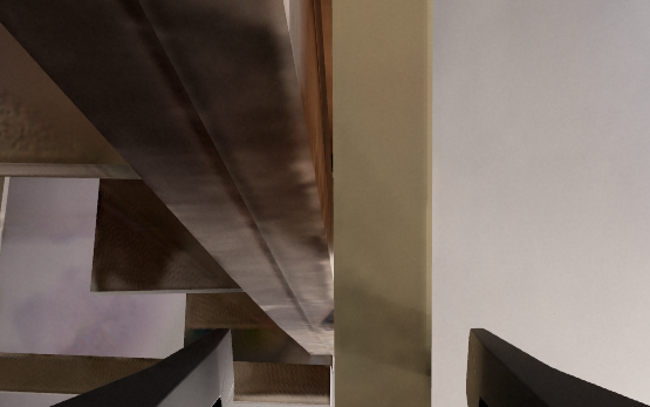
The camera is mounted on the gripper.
Depth to the small wooden board located at [371, 106], please. [centimetres] 15.0
When you look at this photo, can you tell me which of the two, the surface at [143, 38] or the surface at [130, 133], is positioned farther away from the camera that took it? surface at [130, 133]
For this image, is the surface at [360, 217] less than 6 cm away from the camera? Write 1 for yes and 0 for no. 0
How far does the camera sit from the surface at [399, 157]? [centimetres] 15.1
Who's closer to the camera, the surface at [560, 391] or the surface at [381, 169]? surface at [560, 391]
what depth is the surface at [216, 245] at
[centimetres] 30.0
Measure the straight-line distance from the surface at [360, 217] to the small wooden board located at [371, 106]. [centimetres] 2.0
